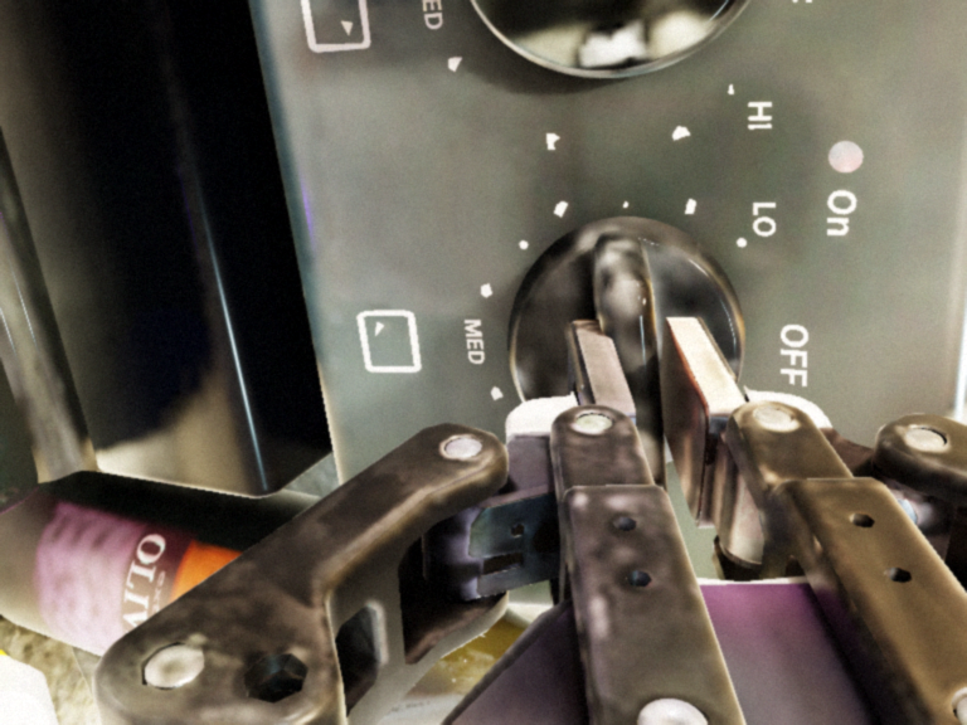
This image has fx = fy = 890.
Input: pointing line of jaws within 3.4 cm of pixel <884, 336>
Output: No.
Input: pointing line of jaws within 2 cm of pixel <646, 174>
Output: No.
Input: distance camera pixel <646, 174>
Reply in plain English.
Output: The camera sees pixel <646, 174> at a depth of 17.1 cm.
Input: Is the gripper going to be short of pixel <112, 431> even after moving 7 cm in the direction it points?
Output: Yes.
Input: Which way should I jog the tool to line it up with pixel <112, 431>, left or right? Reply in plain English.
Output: Aligning the TCP with pixel <112, 431> requires a shift to the left.
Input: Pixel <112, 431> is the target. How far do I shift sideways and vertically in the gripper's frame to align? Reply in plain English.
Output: The sideways and vertical offset from the gripper's axis to pixel <112, 431> is 15.4 cm left and 7.8 cm down.
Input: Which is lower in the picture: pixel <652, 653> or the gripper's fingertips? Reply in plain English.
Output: In the picture, pixel <652, 653> appears lower than the gripper's fingertips.
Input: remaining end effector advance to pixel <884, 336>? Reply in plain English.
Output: In the gripper's forward direction, the gap from the tips to pixel <884, 336> measures 0.6 cm.
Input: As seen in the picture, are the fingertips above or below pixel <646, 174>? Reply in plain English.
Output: The fingertips appear below pixel <646, 174> in the picture.
